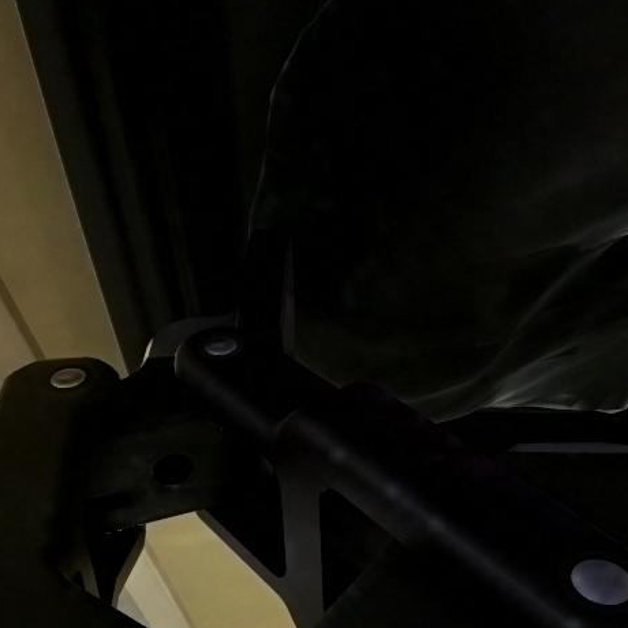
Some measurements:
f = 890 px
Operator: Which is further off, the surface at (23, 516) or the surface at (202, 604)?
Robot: the surface at (202, 604)
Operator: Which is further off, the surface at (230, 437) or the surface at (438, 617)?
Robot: the surface at (230, 437)
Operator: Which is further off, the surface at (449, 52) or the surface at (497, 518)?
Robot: the surface at (449, 52)
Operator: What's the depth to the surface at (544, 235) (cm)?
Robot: around 13.7 centimetres
